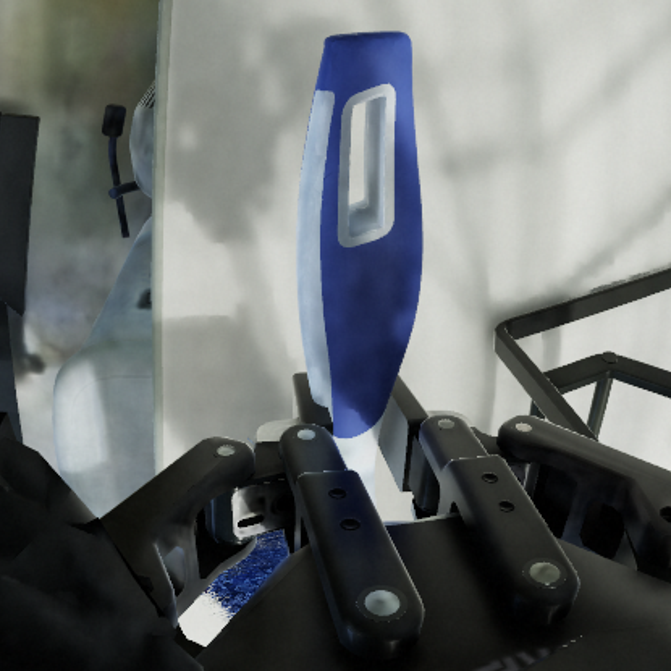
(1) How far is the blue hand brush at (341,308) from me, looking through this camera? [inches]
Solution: 4.8 in.
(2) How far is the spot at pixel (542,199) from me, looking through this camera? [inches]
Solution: 9.8 in.
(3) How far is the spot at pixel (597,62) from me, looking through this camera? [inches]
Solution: 8.5 in.
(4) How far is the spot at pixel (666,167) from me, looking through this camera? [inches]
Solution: 10.2 in.
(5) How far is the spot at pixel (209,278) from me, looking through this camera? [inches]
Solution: 8.9 in.
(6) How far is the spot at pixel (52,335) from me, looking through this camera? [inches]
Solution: 44.6 in.
